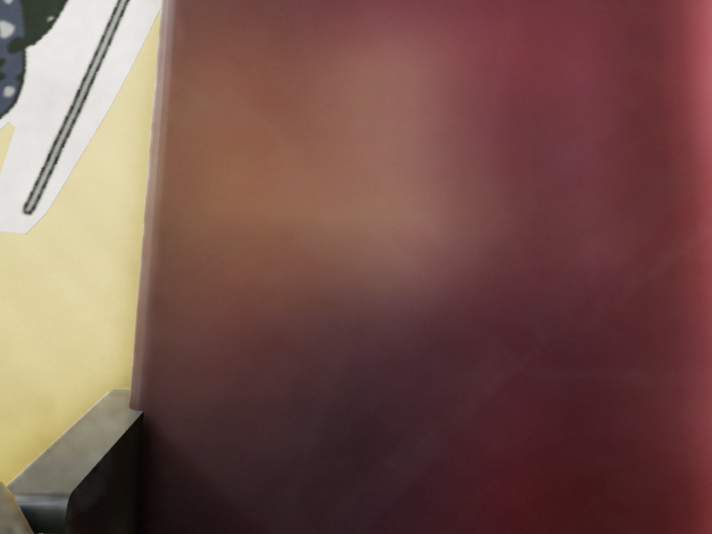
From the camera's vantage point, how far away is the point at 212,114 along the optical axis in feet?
0.38

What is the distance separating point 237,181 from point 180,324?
0.049 ft

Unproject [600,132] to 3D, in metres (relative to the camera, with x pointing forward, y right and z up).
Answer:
(0.111, 0.024, 0.013)

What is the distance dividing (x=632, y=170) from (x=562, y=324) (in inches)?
0.67

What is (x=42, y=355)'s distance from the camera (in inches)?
5.36

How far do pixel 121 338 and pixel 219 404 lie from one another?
0.03m

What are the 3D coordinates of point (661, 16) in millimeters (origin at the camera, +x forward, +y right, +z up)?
(114, 31, 25)

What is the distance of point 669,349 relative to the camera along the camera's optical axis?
0.343ft

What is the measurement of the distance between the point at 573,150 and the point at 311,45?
28 mm

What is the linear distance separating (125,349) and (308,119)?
4.0 cm

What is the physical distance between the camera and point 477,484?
0.10m

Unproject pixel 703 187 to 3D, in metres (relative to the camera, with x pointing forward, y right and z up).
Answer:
(0.109, 0.033, 0.008)

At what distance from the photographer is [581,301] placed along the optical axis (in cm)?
10.6

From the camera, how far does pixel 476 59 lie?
0.11m

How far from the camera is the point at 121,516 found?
0.10 m

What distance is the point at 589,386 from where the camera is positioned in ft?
0.34

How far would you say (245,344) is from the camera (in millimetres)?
108

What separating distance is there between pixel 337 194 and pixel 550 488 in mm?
34
